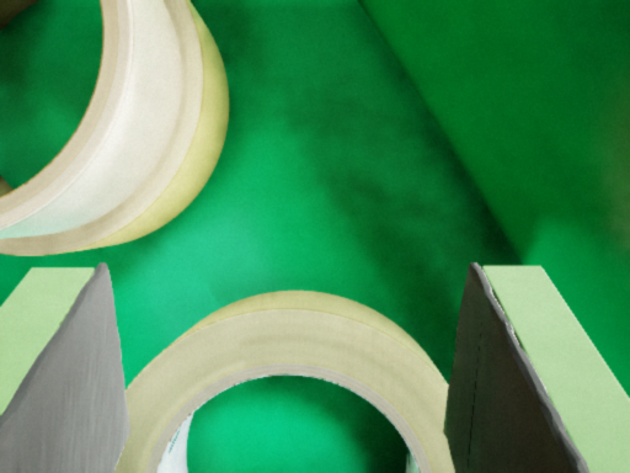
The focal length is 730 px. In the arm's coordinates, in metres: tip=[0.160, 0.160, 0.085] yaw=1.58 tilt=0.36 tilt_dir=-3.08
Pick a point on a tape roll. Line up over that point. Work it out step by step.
Tape roll: at (79, 176)
Where the gripper would land: (316, 260)
Gap right in the picture ≈ -0.046 m
Gap up in the picture ≈ 0.024 m
Picture right, in the arm's axes = (cos(yaw), sin(yaw)) = (cos(1.58), sin(1.58)) = (-0.009, 1.000)
Picture up, in the arm's axes = (-sin(yaw), cos(yaw)) = (-1.000, -0.009)
Move = gap right · picture right + gap up · picture up = -0.046 · (-0.009, 1.000) + 0.024 · (-1.000, -0.009) = (-0.024, -0.046) m
Target = tip + move = (0.160, 0.160) + (-0.024, -0.046) = (0.136, 0.114) m
Distance to move = √((-0.024)² + (-0.046)²) = 0.052 m
Lined up before moving (within 0.02 m)? 0.052 ≥ 0.02, so no
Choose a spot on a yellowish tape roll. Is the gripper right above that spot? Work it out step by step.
Yellowish tape roll: at (117, 226)
Where the gripper would land: (316, 260)
Gap right in the picture ≈ -0.053 m
Gap up in the picture ≈ 0.013 m
Picture right, in the arm's axes = (cos(yaw), sin(yaw)) = (cos(1.58), sin(1.58)) = (-0.009, 1.000)
Picture up, in the arm's axes = (-sin(yaw), cos(yaw)) = (-1.000, -0.009)
Move = gap right · picture right + gap up · picture up = -0.053 · (-0.009, 1.000) + 0.013 · (-1.000, -0.009) = (-0.013, -0.053) m
Target = tip + move = (0.160, 0.160) + (-0.013, -0.053) = (0.147, 0.107) m
Distance to move = √((-0.013)² + (-0.053)²) = 0.055 m
Lined up (within 0.02 m)? 0.055 ≥ 0.02, so no
